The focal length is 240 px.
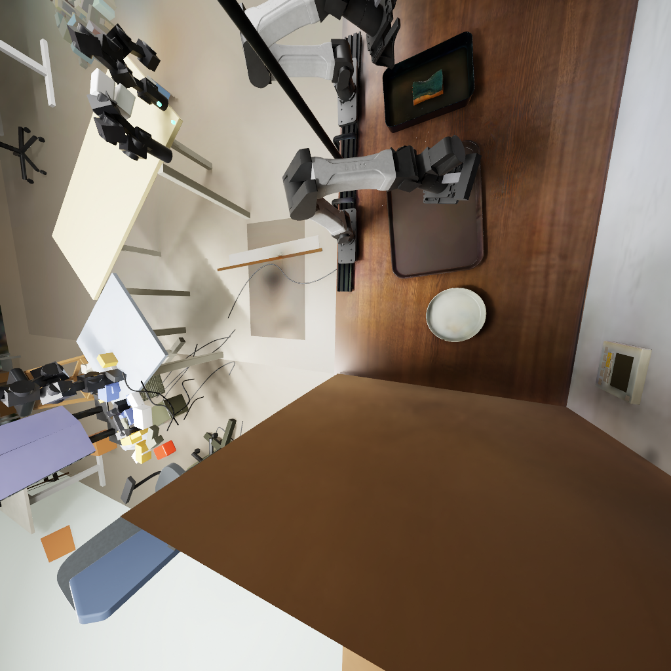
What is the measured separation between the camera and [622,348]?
54.5 centimetres

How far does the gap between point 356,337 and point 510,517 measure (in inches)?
28.49

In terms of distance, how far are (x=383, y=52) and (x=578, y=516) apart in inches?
45.70

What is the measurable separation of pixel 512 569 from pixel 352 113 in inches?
47.95

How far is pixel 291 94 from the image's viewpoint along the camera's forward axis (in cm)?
55.8

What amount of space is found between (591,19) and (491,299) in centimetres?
76.8

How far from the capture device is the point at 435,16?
2.509 feet

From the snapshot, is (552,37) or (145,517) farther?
(552,37)

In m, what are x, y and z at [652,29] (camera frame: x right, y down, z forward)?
(0.744, -0.716, 0.557)

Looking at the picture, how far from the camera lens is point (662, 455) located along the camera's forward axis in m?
0.45

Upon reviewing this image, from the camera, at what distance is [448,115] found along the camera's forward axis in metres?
0.78

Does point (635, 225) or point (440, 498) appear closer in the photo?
point (440, 498)

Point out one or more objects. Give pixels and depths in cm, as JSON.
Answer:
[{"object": "plate", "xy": [459, 312], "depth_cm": 82.7}, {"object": "small black tray", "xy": [445, 53], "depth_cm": 75.7}]

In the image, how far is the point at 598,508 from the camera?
1.159 feet

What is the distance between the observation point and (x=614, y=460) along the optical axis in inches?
18.77

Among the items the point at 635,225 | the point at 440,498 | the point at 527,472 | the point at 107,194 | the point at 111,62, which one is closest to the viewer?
the point at 440,498

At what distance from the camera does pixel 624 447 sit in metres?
0.53

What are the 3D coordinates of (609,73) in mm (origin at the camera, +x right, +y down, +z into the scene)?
(740, -707, 642)
